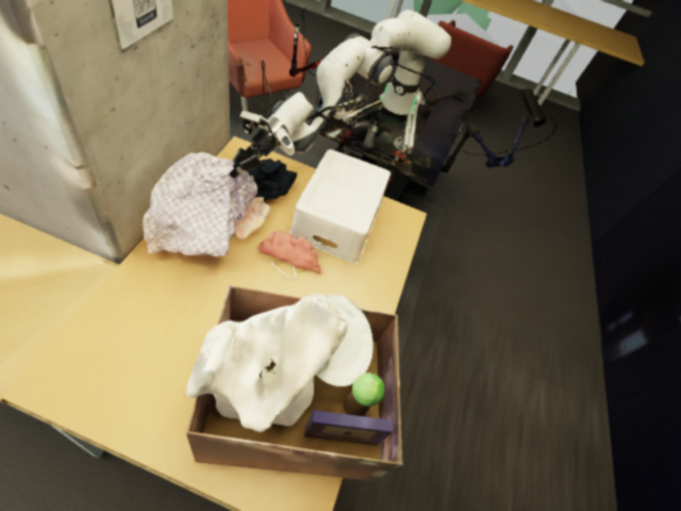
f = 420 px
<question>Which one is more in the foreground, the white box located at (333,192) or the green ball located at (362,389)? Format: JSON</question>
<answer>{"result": "green ball"}</answer>
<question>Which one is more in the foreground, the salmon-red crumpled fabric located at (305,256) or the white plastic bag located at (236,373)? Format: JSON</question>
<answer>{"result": "white plastic bag"}</answer>
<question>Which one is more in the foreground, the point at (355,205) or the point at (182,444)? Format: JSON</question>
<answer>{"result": "point at (182,444)"}</answer>
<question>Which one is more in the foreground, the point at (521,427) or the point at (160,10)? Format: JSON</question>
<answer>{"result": "point at (160,10)"}</answer>
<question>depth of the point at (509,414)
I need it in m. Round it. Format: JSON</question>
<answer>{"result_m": 2.1}</answer>
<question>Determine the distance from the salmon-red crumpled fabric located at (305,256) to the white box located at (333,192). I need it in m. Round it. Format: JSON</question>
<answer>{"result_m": 0.3}</answer>
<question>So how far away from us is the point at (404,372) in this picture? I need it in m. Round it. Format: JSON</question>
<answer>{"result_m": 2.1}</answer>
